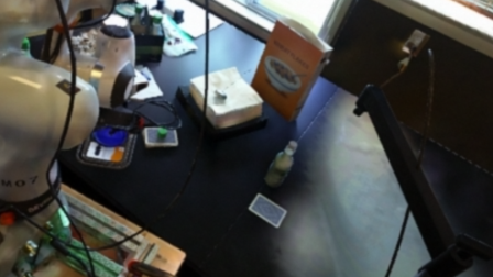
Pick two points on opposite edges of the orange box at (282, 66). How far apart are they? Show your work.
True span: about 20.2 cm
Endpoints: (261, 55), (315, 83)
Span in the image = sqrt((315 - 261)^2 + (83 - 55)^2) = 61 px
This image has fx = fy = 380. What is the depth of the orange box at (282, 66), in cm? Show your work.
Distance from the camera = focal length * true span / span in the image = 380 * 20.2 / 61 = 125.8 cm
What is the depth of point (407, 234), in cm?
106.0
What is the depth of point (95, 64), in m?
0.748
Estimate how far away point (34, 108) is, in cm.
47.2
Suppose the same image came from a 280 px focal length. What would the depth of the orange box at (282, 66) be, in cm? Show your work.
Distance from the camera = focal length * true span / span in the image = 280 * 20.2 / 61 = 92.7 cm
